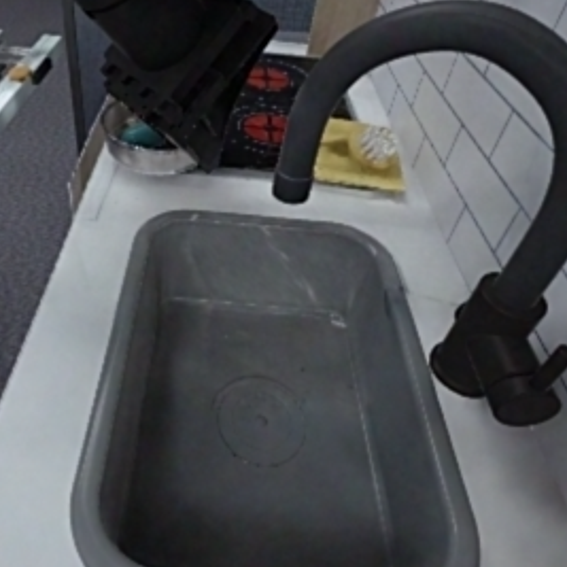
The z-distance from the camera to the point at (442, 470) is 26.9 centimetres.
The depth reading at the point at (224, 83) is 29.5 centimetres.
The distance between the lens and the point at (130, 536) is 28.0 centimetres.
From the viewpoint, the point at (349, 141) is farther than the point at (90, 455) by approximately 19.6 centimetres.
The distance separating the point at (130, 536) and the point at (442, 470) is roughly 16.4 centimetres.
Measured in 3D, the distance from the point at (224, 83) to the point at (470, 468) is 24.7 centimetres.
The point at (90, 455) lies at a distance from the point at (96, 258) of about 13.6 centimetres.
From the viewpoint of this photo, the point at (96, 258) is 32.2 centimetres away.
